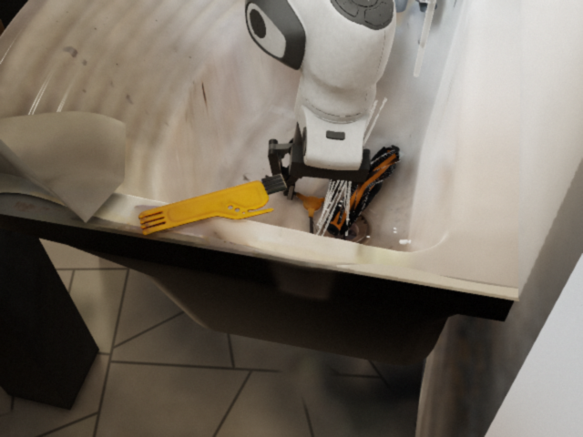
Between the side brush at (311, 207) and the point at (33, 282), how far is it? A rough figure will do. 52 centimeters
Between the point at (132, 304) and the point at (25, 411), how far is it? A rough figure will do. 31 centimeters
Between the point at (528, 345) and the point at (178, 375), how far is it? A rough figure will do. 106 centimeters
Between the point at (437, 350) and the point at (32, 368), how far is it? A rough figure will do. 72 centimeters
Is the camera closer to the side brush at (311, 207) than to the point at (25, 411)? yes
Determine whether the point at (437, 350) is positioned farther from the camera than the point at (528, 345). yes
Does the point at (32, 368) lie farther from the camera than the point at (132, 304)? no
